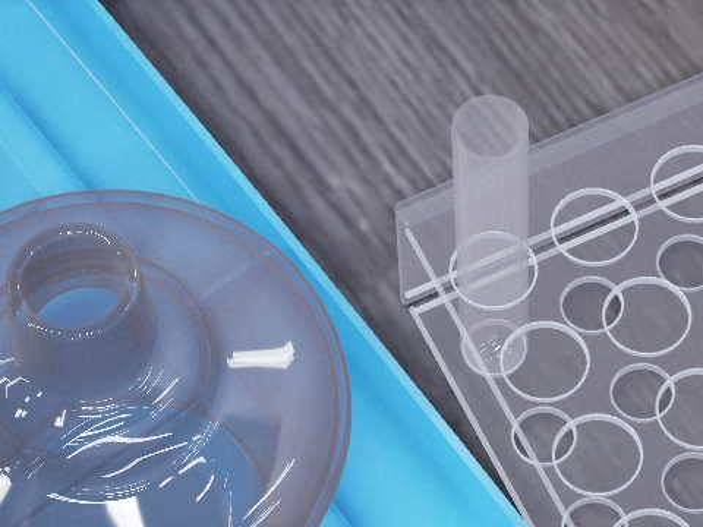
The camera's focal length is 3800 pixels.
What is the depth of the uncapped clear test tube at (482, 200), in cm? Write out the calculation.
Physical size ≈ 1.2 cm
Edges: (454, 200), (528, 200)
Size in pixels = 528 − 454 = 74 px
Depth = focal length × physical size / size in pixels = 3800 × 1.2 / 74 = 61.6 cm
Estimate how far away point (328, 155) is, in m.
0.675
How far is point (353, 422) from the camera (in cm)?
64.7
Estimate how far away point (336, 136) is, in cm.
67.7
